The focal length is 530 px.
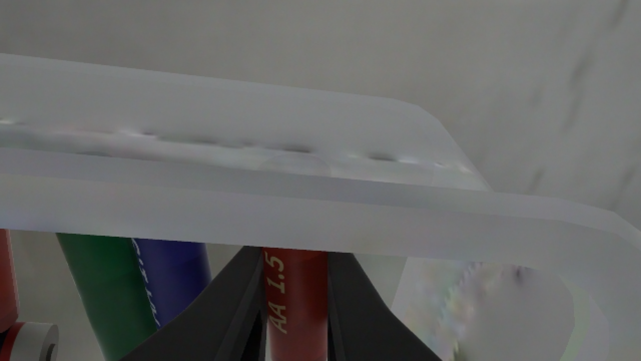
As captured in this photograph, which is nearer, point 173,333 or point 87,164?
point 87,164

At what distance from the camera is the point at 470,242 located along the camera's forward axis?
0.05 metres

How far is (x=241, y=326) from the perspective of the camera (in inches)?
3.14

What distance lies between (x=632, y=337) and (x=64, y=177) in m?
0.07

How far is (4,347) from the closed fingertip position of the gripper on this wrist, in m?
0.07

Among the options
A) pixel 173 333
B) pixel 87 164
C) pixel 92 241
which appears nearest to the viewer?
pixel 87 164

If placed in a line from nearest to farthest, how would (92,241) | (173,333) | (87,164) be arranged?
1. (87,164)
2. (173,333)
3. (92,241)

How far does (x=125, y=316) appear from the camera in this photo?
0.349ft

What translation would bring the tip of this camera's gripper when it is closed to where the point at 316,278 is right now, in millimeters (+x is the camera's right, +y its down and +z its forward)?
(4, 2, -11)

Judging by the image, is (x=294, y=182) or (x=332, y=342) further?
(x=332, y=342)

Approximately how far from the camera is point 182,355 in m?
0.06

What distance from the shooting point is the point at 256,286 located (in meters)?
0.09

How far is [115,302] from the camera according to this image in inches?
4.08

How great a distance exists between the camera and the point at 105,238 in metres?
0.10

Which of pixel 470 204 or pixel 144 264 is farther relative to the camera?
pixel 144 264

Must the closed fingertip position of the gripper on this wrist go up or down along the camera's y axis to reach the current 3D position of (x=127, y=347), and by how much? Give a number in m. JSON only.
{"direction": "down", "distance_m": 0.018}

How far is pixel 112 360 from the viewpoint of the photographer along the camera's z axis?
0.371ft

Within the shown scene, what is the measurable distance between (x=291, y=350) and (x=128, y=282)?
3.6 centimetres

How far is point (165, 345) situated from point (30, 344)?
0.07 meters

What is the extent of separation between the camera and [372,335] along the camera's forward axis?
0.222 ft

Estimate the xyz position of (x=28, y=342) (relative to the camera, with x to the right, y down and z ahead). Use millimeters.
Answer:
(-63, 35, 114)

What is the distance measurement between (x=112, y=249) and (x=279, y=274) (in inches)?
1.23

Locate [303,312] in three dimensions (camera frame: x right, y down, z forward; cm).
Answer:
(-0.3, 2.6, 10.5)

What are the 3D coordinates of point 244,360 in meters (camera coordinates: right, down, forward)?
(-0.014, 0.033, 0.096)

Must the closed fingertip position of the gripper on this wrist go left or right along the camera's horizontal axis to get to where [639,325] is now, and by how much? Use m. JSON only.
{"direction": "right", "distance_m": 0.042}

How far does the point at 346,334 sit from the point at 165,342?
23mm
